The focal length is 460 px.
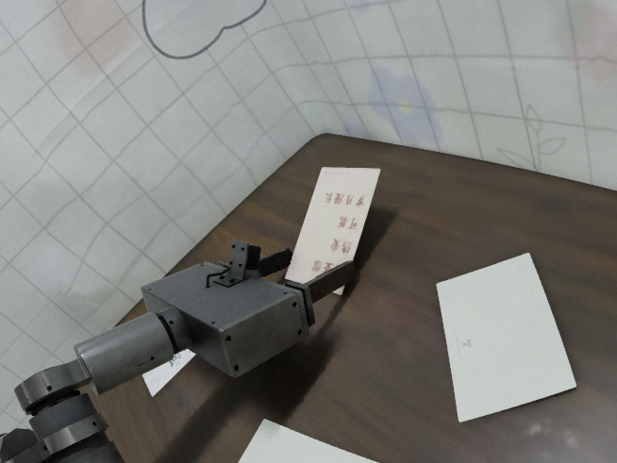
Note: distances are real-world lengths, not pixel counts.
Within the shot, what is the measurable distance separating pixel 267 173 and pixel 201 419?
0.44 meters

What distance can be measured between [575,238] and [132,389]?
0.54 meters

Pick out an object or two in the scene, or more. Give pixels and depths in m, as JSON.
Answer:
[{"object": "white postcard", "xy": [350, 194], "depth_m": 0.513}]

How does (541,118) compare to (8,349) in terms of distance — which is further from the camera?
(8,349)

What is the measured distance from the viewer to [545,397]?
28.9cm

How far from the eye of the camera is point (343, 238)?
0.50m

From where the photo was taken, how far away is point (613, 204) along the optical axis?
14.63 inches

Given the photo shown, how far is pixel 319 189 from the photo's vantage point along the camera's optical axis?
1.813 feet

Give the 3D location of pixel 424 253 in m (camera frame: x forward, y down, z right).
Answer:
(0.461, 0.022, 0.118)

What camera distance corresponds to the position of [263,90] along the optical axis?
2.309 ft

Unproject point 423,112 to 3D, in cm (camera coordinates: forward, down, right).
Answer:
(54.8, -14.9, 14.2)

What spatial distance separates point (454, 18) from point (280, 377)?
39.6 cm

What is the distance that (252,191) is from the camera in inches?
29.85

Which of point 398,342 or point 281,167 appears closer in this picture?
point 398,342

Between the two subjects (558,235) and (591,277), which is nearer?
(591,277)

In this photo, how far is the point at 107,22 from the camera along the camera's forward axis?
1.706 ft

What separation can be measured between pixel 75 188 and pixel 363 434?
0.48 meters

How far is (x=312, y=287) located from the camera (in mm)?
431
